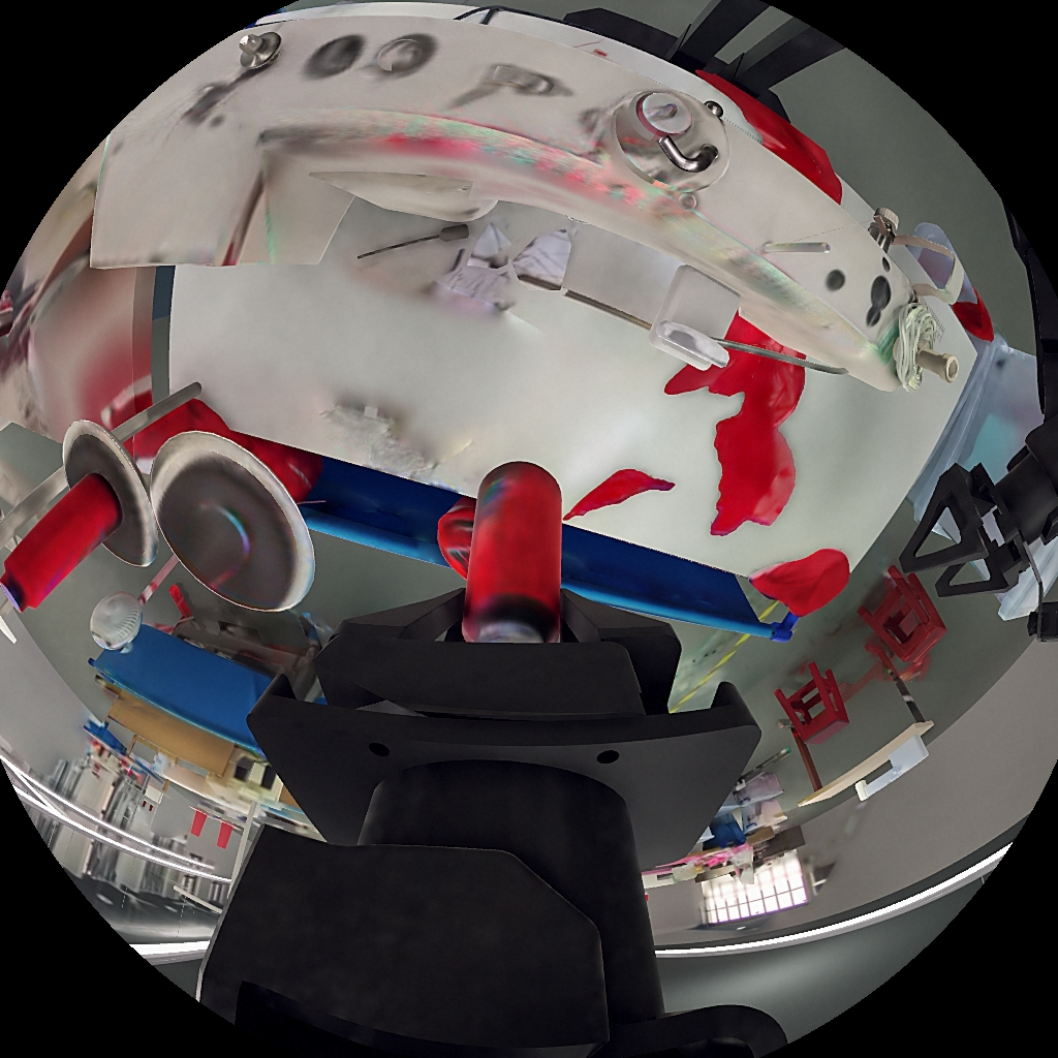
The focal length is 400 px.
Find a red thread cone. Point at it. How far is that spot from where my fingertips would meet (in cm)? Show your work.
Where the fingertips would meet: at (513, 602), depth ~ 16.5 cm
Red thread cone: at (509, 539), depth ~ 15.8 cm
Ahead = object depth - fingertip depth = 15.8 - 16.5 = -0.7 cm
Right of the fingertips ~ -0.1 cm
Down from the fingertips ~ -2.6 cm
Distance = sqrt(ahead**2 + right**2 + down**2) = sqrt((-0.7)**2 + (-0.1)**2 + (-2.6)**2) = 2.7 cm
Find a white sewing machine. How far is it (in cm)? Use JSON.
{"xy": [290, 151], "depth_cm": 10.6}
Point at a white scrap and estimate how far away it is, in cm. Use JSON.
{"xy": [542, 267], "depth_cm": 31.1}
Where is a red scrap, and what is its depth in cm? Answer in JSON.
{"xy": [815, 570], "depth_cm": 53.4}
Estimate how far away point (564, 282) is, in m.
0.320
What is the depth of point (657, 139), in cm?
9.8
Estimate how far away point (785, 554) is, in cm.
51.5
